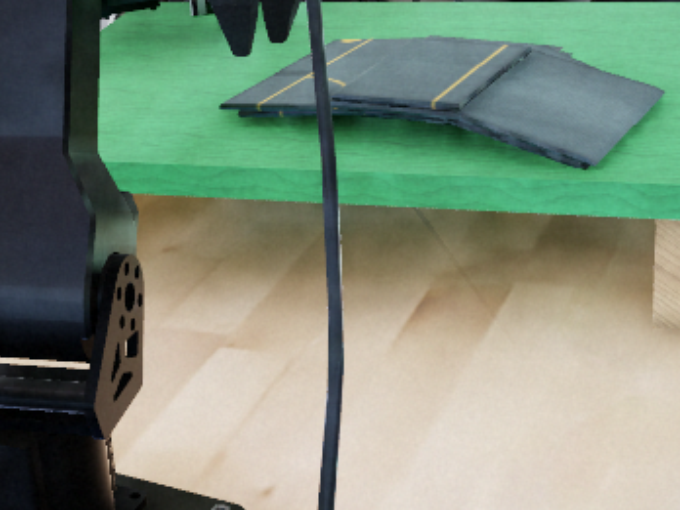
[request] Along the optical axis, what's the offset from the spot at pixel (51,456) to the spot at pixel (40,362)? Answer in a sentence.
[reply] It's 249 millimetres farther away.
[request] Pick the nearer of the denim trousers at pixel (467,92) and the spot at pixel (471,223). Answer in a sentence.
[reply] The denim trousers at pixel (467,92) are nearer the lens.
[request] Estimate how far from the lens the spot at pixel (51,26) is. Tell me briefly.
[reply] Approximately 586 millimetres.
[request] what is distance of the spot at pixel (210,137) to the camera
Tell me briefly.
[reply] About 893 millimetres.
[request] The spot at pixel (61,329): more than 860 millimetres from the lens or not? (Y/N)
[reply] N
